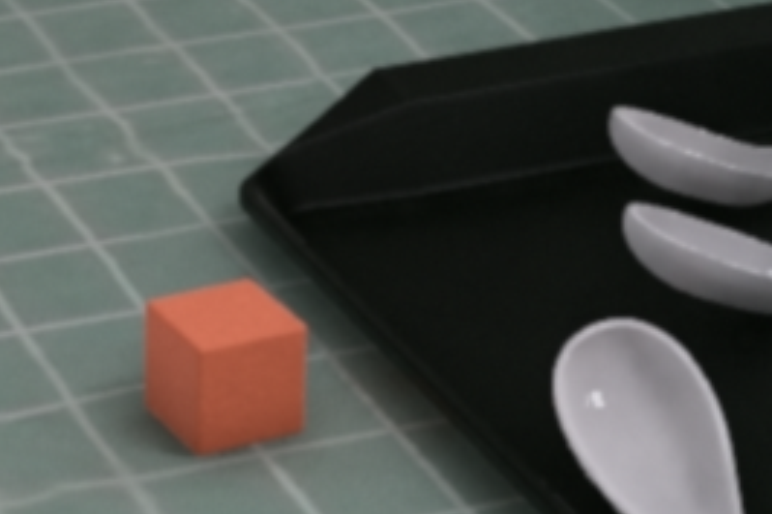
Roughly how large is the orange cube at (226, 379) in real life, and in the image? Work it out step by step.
Actual size: about 4.7 cm
Edge pixels: (226, 285), (226, 449)
Apparent size = 449 - 285 = 164 px
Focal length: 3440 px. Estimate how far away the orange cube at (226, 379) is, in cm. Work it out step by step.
Depth = focal length * actual size / apparent size = 3440 * 4.7 / 164 = 98.6 cm
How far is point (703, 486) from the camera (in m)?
0.88
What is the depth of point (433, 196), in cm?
106.8
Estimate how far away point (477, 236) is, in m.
1.04
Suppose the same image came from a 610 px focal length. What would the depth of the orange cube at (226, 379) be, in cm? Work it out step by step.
Depth = focal length * actual size / apparent size = 610 * 4.7 / 164 = 17.5 cm
